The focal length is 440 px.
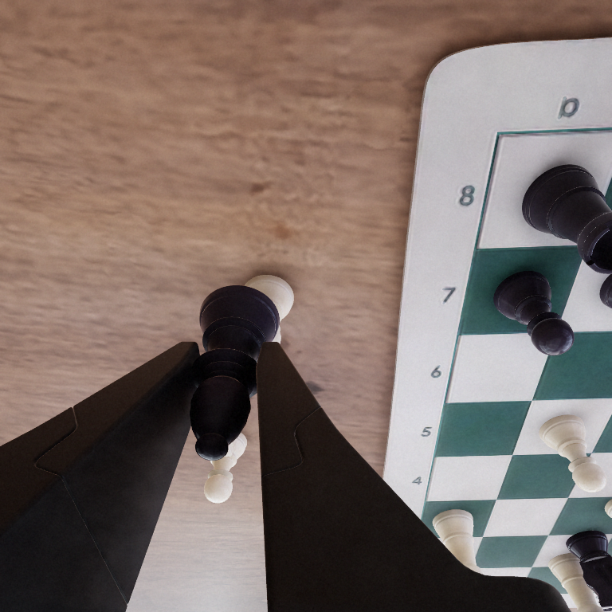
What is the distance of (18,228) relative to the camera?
153 millimetres

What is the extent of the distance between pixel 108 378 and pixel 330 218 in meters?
0.121

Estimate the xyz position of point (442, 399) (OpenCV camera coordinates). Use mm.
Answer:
(61, 42, 198)

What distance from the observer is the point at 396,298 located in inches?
6.70

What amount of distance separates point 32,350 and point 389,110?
167 mm

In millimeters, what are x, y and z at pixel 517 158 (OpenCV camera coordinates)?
(66, -46, 137)

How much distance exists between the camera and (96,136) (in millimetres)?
136

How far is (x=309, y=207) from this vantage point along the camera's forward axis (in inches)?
5.88

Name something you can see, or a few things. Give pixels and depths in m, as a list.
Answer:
- white pawn [566, 432]: 0.199 m

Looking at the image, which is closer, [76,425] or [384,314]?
[76,425]

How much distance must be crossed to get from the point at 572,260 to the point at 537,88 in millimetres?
63

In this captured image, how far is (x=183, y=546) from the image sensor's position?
0.904 ft

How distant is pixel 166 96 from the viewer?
5.10 inches

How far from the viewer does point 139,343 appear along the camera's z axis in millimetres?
183

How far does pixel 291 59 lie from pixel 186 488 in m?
0.214

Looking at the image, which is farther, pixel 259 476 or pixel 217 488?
pixel 259 476

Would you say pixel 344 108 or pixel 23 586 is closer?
pixel 23 586

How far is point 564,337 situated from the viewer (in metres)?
0.138
